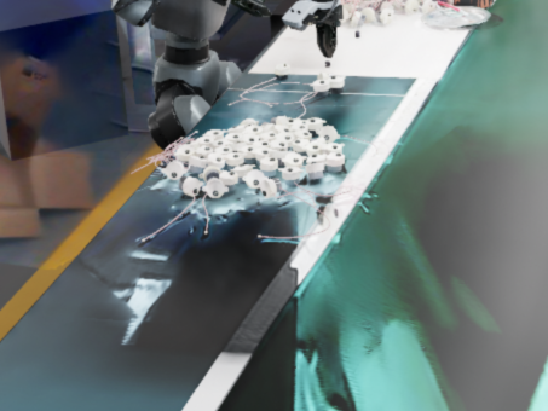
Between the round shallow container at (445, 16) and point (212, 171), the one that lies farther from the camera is the round shallow container at (445, 16).
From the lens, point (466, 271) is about 2.9 m away.
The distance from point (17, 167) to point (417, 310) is 2.8 m.
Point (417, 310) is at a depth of 2.8 m.
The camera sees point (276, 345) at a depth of 2.7 m.
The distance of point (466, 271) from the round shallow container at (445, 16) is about 1.2 m.
